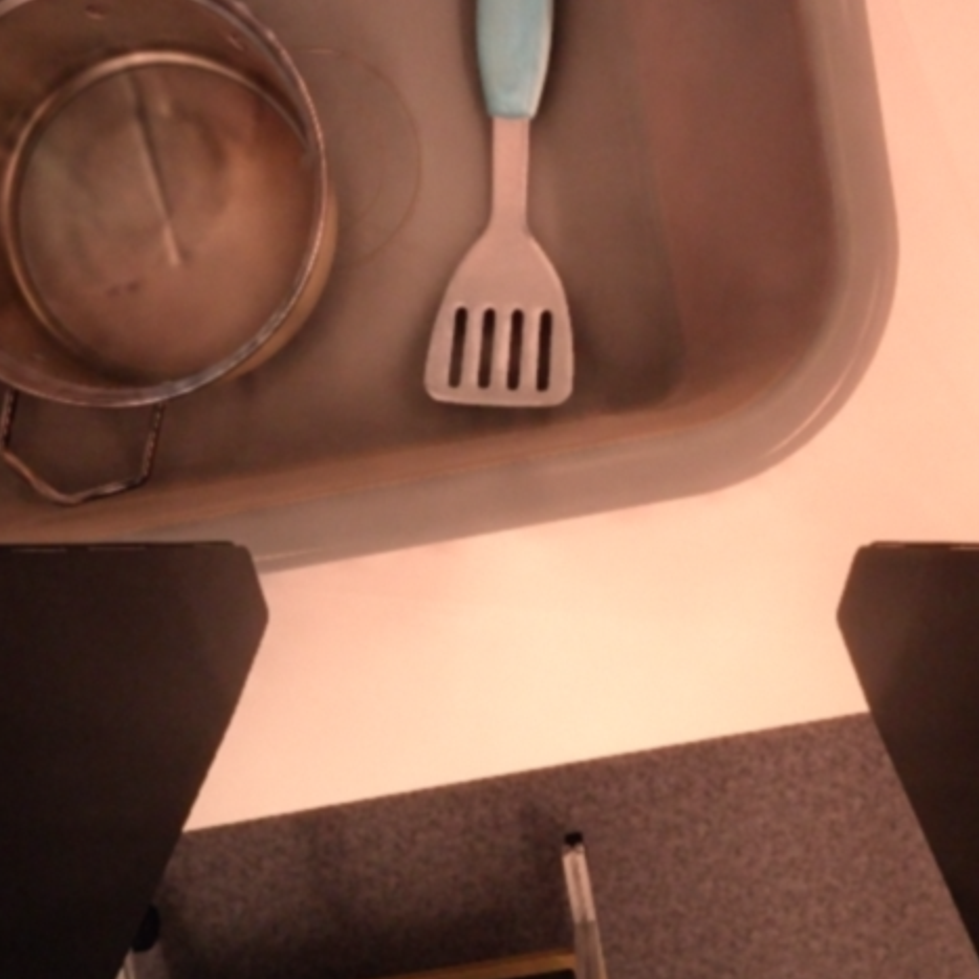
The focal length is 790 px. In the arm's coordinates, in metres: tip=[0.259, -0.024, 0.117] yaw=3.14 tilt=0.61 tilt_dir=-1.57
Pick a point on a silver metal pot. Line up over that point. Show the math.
Silver metal pot: pixel (68, 273)
Spot straight below the gripper: (552, 524)
Offset right in the image ≈ -0.126 m
Offset up in the image ≈ 0.059 m
Image right, in the arm's axes = (cos(yaw), sin(yaw)) = (cos(3.14), sin(3.14)) = (-1.000, 0.002)
Image up, in the arm's axes = (-sin(yaw), cos(yaw)) = (-0.002, -1.000)
Move = offset right × image right + offset up × image up = -0.126 × (-1.000, 0.002) + 0.059 × (-0.002, -1.000) = (0.126, -0.059) m
New position = tip + move = (0.259, -0.024) + (0.126, -0.059) = (0.385, -0.083) m
Length of the move = √(0.126² + (-0.059)²) = 0.139 m
Lined up before the move (within 0.02 m)? 0.139 ≥ 0.02, so no
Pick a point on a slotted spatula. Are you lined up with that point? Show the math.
Slotted spatula: pixel (493, 281)
Spot straight below the gripper: (552, 524)
Offset right in the image ≈ -0.015 m
Offset up in the image ≈ 0.056 m
Image right, in the arm's axes = (cos(yaw), sin(yaw)) = (cos(3.14), sin(3.14)) = (-1.000, 0.002)
Image up, in the arm's axes = (-sin(yaw), cos(yaw)) = (-0.002, -1.000)
Move = offset right × image right + offset up × image up = -0.015 × (-1.000, 0.002) + 0.056 × (-0.002, -1.000) = (0.015, -0.056) m
New position = tip + move = (0.259, -0.024) + (0.015, -0.056) = (0.274, -0.080) m
Length of the move = √(0.015² + (-0.056)²) = 0.058 m
Lined up (within 0.02 m)? 0.058 ≥ 0.02, so no
